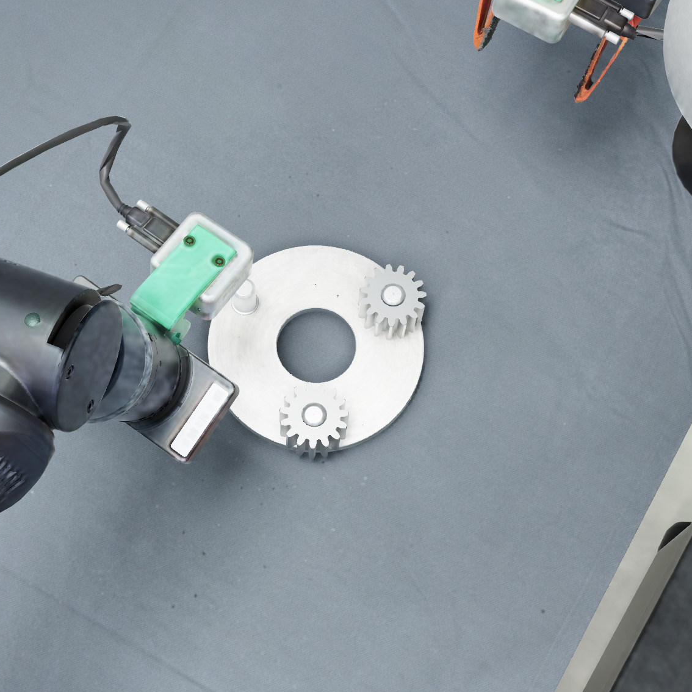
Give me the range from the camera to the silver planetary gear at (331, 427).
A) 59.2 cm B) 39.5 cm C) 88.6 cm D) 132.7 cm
C

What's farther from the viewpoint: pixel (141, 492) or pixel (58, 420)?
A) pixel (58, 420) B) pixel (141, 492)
B

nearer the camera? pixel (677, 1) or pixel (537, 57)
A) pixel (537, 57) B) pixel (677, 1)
B

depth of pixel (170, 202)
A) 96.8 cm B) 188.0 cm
A

